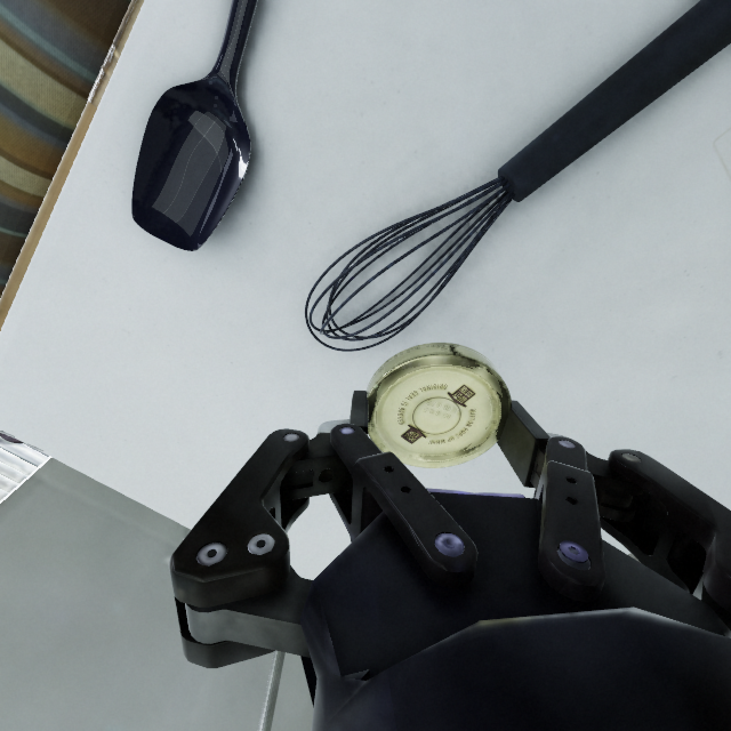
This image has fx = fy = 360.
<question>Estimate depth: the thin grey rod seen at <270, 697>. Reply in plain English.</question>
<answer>Close to 45.6 cm.</answer>
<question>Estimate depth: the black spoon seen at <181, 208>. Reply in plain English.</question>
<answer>Close to 21.1 cm.</answer>
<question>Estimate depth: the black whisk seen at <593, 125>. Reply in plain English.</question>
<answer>Close to 17.2 cm.</answer>
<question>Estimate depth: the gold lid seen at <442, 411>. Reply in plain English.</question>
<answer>Close to 15.8 cm.</answer>
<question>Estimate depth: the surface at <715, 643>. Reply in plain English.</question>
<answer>Close to 3.9 cm.</answer>
